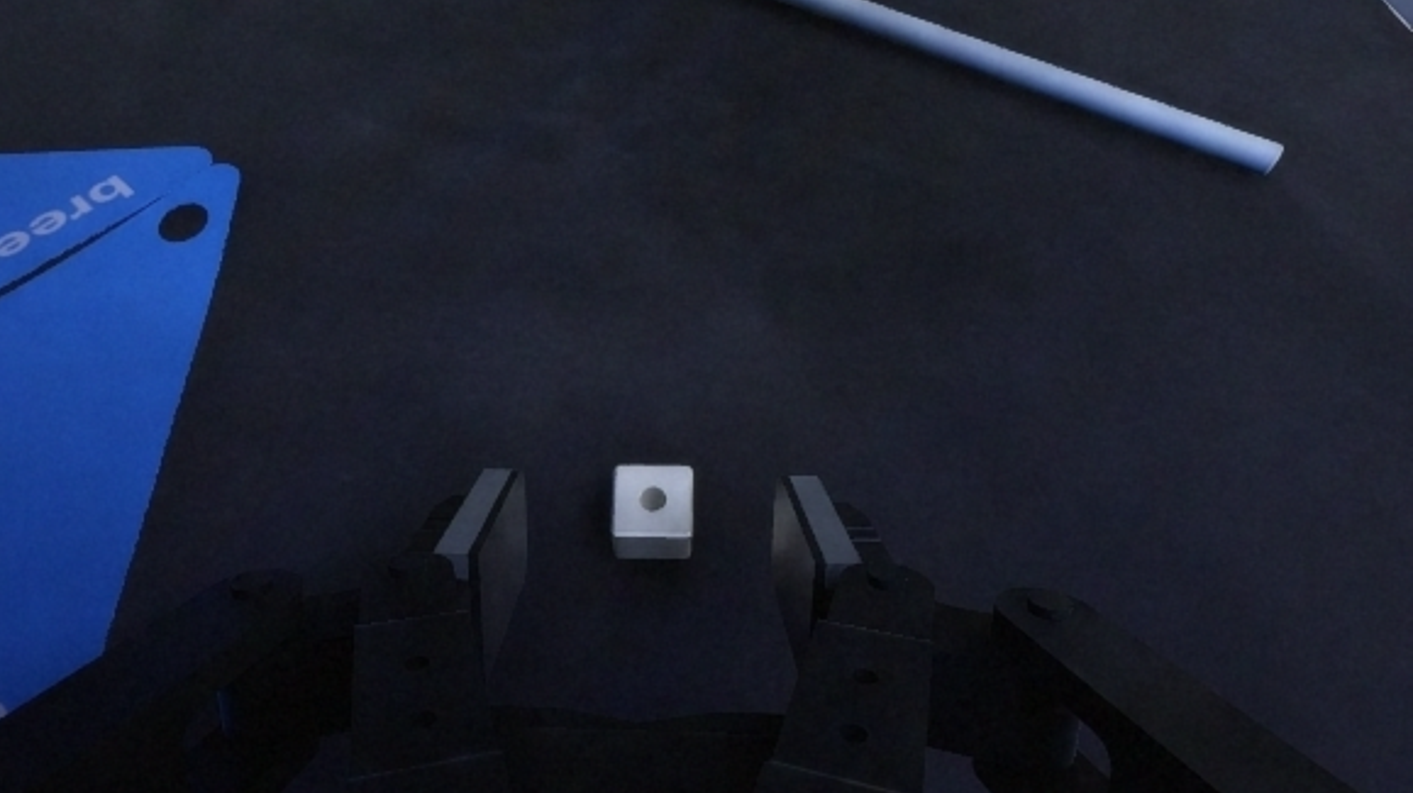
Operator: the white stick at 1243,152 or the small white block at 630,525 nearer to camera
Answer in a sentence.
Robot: Of the white stick at 1243,152 and the small white block at 630,525, the one in front from the camera's view is the small white block.
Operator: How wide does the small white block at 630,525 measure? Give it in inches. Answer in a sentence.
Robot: Measured across, the small white block at 630,525 comes to 0.7 inches.
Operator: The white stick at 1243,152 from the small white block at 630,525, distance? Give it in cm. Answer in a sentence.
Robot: The small white block at 630,525 lies at a distance from the white stick at 1243,152 of about 21.0 centimetres.
